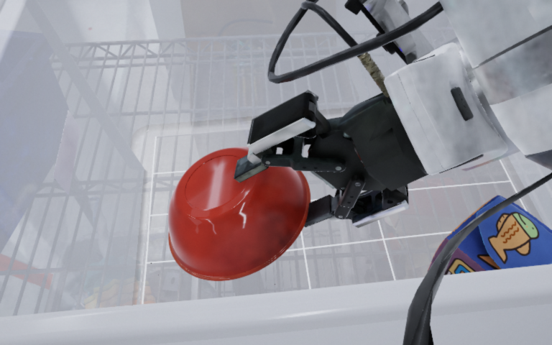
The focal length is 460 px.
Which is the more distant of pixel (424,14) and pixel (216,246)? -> Pixel (216,246)
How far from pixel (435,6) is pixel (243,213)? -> Approx. 25.0 centimetres
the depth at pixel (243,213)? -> Approx. 41.7 centimetres
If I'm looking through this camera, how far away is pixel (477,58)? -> Approx. 20.9 centimetres
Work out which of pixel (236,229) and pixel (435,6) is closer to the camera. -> Pixel (435,6)
